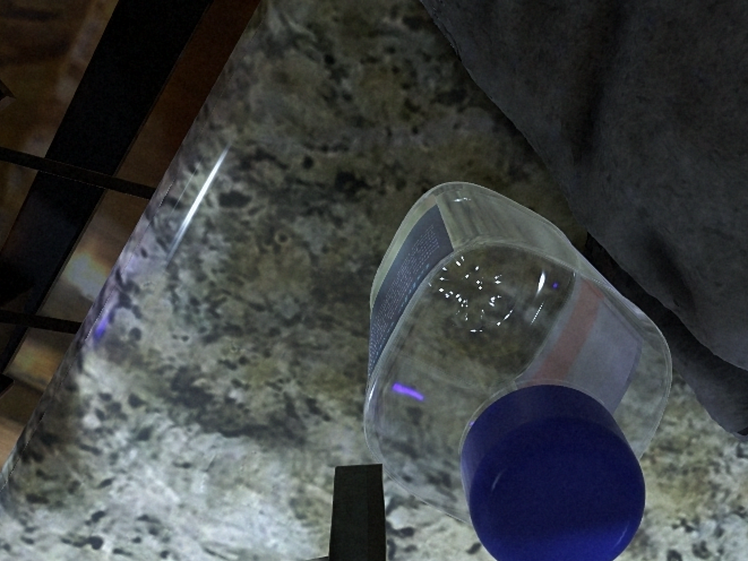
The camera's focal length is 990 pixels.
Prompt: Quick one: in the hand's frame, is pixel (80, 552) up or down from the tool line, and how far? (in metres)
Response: You'd move 0.105 metres down.

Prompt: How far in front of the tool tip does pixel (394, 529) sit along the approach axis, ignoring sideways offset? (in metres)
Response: I'd say 0.179 metres.

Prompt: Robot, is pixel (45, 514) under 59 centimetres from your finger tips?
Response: yep

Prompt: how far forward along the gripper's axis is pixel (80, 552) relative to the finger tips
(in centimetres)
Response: 17.9 centimetres more.

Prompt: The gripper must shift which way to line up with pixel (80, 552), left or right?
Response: Left, no doubt.

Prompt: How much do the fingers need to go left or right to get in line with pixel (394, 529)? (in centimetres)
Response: 3.0 centimetres left, more or less.

